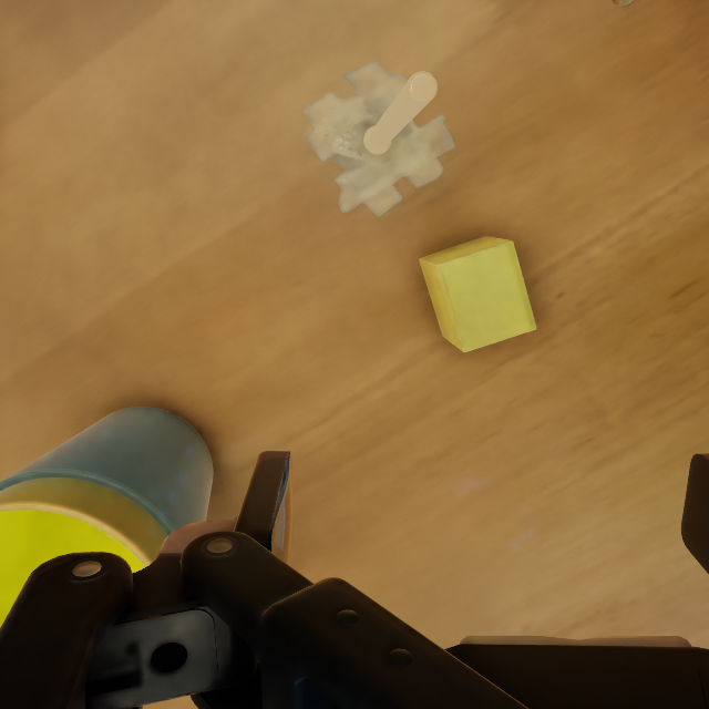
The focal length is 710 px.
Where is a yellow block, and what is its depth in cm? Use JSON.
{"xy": [479, 287], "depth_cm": 25.2}
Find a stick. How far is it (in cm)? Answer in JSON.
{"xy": [425, 84], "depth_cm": 16.8}
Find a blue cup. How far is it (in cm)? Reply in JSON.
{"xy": [134, 442], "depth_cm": 25.1}
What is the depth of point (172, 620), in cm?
10.2
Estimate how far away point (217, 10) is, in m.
0.25
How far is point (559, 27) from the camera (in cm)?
25.2
